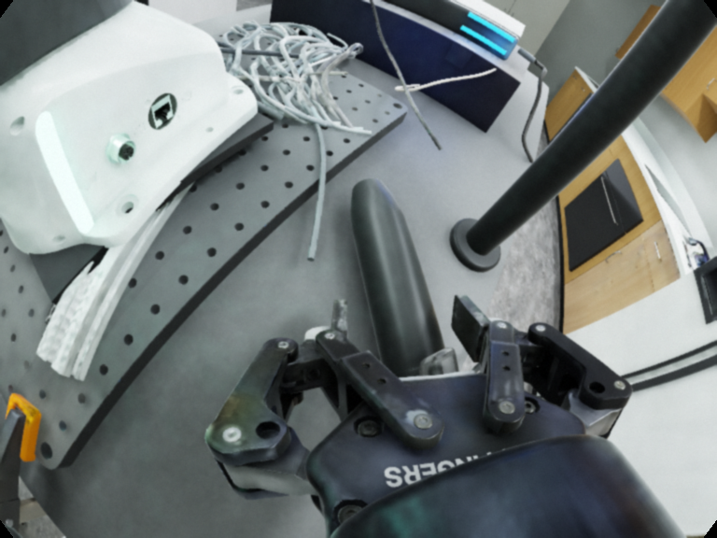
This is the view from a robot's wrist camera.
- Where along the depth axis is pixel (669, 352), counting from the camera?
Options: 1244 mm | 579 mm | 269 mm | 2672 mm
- 579 mm
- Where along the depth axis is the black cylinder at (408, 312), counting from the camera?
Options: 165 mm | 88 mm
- 165 mm
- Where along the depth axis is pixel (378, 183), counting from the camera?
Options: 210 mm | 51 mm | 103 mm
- 210 mm
